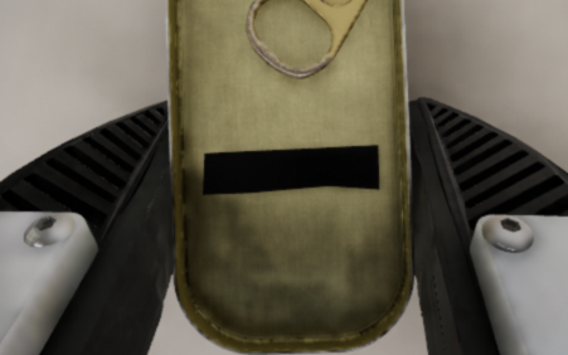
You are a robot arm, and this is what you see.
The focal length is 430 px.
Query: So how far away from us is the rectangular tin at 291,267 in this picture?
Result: 4 inches
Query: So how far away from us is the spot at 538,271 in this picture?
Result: 2 inches
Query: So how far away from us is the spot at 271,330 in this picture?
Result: 4 inches
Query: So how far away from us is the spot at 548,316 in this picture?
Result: 2 inches
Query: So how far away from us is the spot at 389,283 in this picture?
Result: 4 inches
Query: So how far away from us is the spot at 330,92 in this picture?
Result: 4 inches
